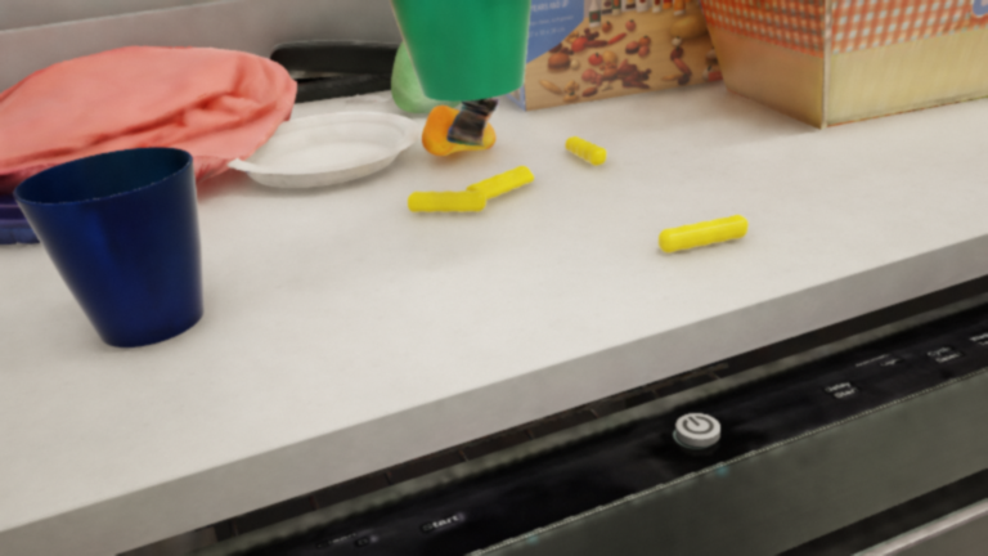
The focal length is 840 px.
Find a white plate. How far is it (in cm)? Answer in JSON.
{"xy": [282, 164], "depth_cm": 65.9}
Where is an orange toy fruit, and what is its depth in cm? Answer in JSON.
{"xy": [448, 126], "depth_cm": 61.4}
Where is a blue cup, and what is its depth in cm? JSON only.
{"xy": [80, 213], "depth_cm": 36.4}
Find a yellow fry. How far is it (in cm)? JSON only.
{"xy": [421, 203], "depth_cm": 53.5}
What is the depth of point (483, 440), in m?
0.849
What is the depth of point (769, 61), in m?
0.648
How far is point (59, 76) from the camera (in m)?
0.720
